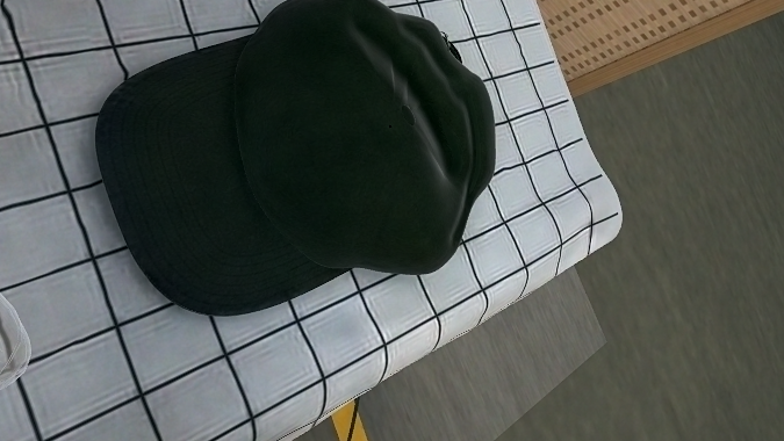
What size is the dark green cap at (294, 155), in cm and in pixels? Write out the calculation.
True span ≈ 26.0 cm
Opposite edges: (113, 211), (489, 96)
Span in pixels = √((489 − 113)² + (211 − 96)²) = 393 px
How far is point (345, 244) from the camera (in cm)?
40.4
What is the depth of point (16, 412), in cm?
32.5
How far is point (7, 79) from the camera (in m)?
0.36
